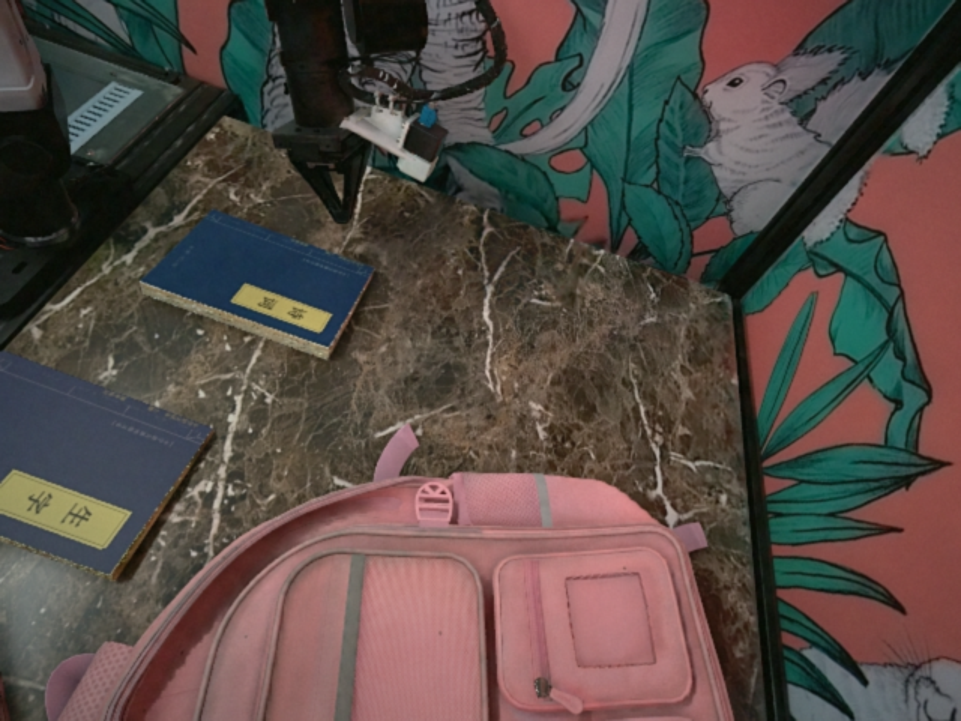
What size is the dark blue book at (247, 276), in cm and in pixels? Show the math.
Actual span ≈ 18.9 cm
Endpoints: (171, 249), (351, 314)
Span in the image = √((351 − 171)² + (314 − 249)²) = 191 px
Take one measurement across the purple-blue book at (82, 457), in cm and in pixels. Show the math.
Actual span ≈ 14.0 cm
Endpoints: (46, 557), (108, 389)
Span in the image = √((108 − 46)² + (557 − 389)²) = 179 px
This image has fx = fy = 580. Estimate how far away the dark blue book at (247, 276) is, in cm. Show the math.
Depth = focal length × actual span / span in the image = 580 × 18.9 / 191 = 57.4 cm
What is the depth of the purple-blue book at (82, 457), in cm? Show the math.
Depth = focal length × actual span / span in the image = 580 × 14.0 / 179 = 45.4 cm
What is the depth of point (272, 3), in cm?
47.8
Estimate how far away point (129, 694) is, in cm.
35.2
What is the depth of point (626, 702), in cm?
40.8
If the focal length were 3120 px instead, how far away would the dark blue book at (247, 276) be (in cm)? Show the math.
Depth = focal length × actual span / span in the image = 3120 × 18.9 / 191 = 308.7 cm
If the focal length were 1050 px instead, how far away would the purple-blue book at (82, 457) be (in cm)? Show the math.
Depth = focal length × actual span / span in the image = 1050 × 14.0 / 179 = 82.1 cm
